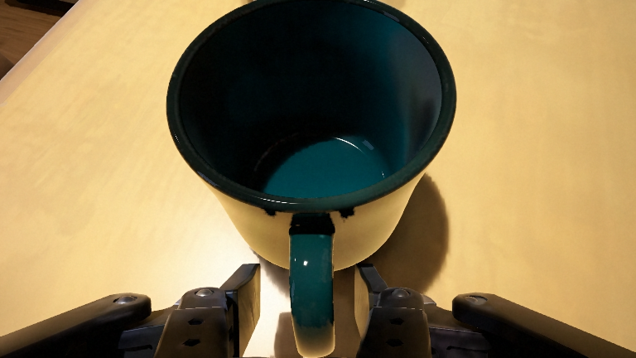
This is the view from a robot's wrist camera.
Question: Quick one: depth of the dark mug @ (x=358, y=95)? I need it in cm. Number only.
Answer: 19.3

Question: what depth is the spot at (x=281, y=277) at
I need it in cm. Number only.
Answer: 18.9

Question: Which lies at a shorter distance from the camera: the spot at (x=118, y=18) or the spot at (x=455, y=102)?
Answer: spot at (x=455, y=102)

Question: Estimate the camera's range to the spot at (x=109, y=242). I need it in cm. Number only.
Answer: 20.1

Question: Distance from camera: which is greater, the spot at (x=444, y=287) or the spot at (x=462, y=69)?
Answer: spot at (x=462, y=69)

